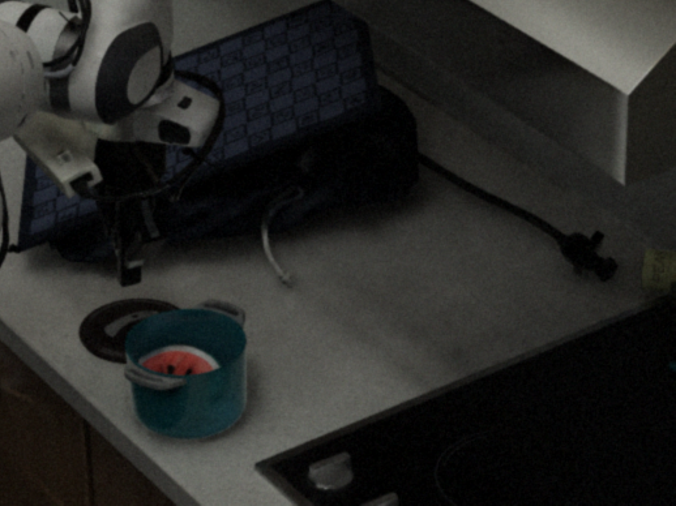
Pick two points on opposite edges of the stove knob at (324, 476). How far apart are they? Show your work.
Physical span: about 4.1 cm
Edge pixels: (309, 483), (350, 467)
Span in the image = sqrt((350 - 309)^2 + (483 - 467)^2) = 44 px
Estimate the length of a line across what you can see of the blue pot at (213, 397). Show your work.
Physical span: about 11.6 cm
Edge pixels: (125, 369), (246, 369)
Span in the image = 246 - 125 = 121 px
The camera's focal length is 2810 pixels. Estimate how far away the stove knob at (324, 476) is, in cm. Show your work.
Distance from the camera = focal length * physical span / span in the image = 2810 * 4.1 / 44 = 261.8 cm
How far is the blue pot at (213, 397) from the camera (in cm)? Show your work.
Distance from the camera = focal length * physical span / span in the image = 2810 * 11.6 / 121 = 269.4 cm
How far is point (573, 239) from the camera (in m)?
2.834
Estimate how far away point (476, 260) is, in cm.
288.4
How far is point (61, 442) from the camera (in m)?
2.825
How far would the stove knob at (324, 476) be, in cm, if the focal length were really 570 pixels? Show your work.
Distance from the camera = focal length * physical span / span in the image = 570 * 4.1 / 44 = 53.1 cm
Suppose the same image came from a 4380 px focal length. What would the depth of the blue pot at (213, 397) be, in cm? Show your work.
Distance from the camera = focal length * physical span / span in the image = 4380 * 11.6 / 121 = 419.9 cm
